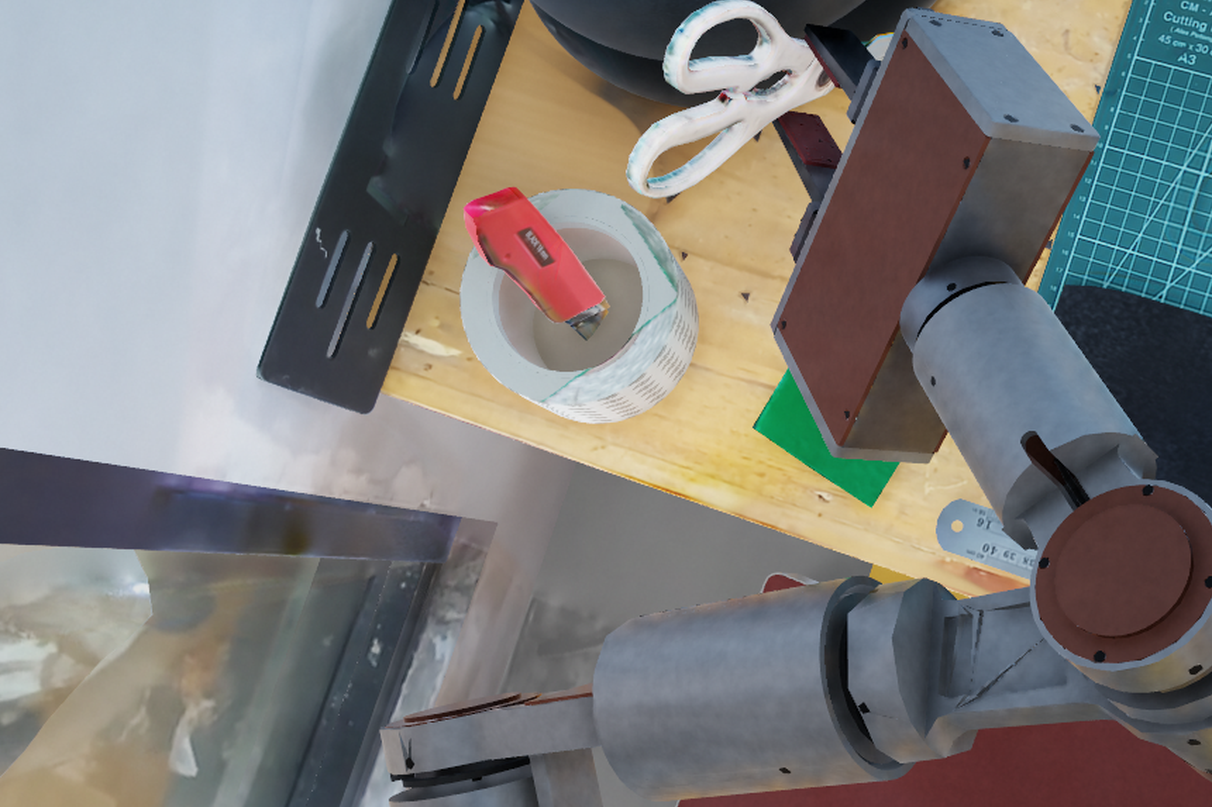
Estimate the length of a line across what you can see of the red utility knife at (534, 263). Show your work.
Real span ~ 3.2 cm
Endpoints: (515, 283), (561, 238)
Apparent span = sqrt((561 - 515)**2 + (283 - 238)**2) = 64 px
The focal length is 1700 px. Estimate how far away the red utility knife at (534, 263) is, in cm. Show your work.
Distance = focal length * real span / apparent span = 1700 * 3.2 / 64 = 85.0 cm
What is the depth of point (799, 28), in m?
0.807
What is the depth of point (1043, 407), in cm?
53.8
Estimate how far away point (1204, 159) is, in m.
0.889
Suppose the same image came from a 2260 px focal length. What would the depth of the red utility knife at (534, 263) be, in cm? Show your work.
Distance = focal length * real span / apparent span = 2260 * 3.2 / 64 = 113.0 cm
